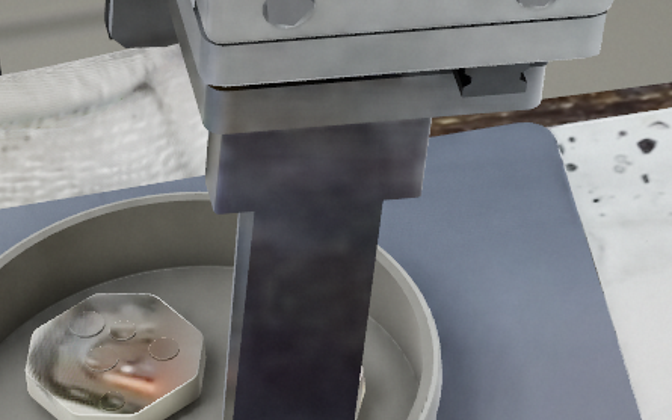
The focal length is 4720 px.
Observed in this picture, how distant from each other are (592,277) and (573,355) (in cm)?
1.6

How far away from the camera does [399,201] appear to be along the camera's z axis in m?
0.662

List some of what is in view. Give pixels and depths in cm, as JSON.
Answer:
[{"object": "octagonal watch component", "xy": [107, 379], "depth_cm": 62.9}]

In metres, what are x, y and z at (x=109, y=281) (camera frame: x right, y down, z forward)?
(-0.031, 0.010, 0.651)

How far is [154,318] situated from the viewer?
637 millimetres

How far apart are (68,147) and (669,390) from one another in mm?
144

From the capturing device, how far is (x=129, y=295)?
2.102ft

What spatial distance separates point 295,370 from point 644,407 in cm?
8.3

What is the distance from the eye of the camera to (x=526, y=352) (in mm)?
639

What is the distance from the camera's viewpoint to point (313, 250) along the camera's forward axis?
550mm

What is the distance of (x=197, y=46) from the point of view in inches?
19.33

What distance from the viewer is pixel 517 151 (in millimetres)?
669

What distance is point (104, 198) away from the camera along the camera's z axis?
0.667 metres

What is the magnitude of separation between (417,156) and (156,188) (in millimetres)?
130

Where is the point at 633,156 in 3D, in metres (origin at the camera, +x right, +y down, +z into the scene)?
(0.042, -0.008, 0.669)
